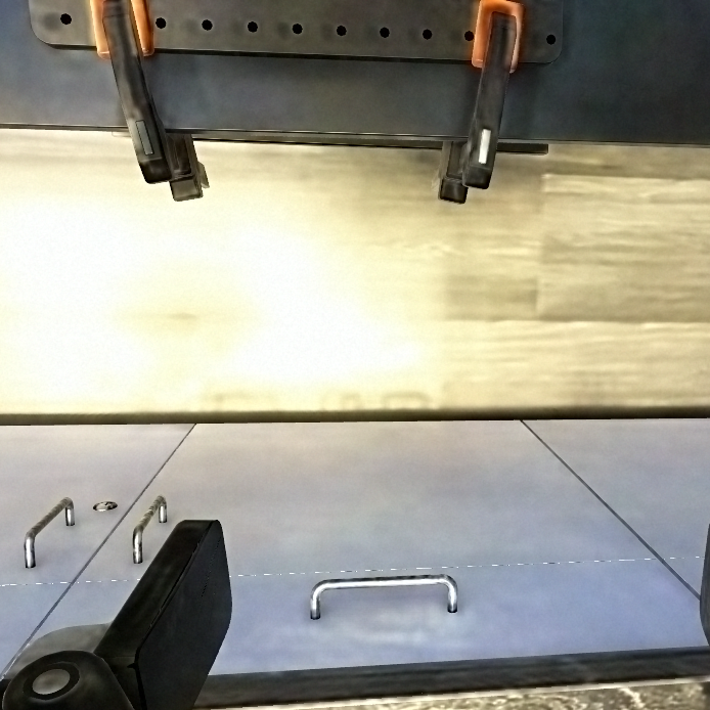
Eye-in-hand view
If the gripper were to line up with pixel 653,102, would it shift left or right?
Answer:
Right
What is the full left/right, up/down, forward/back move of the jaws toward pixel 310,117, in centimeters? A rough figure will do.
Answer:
Left 10 cm, then up 6 cm, then forward 39 cm
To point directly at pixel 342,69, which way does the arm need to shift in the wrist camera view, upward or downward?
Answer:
Up
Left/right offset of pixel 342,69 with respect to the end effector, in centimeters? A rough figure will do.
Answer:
Left 8 cm
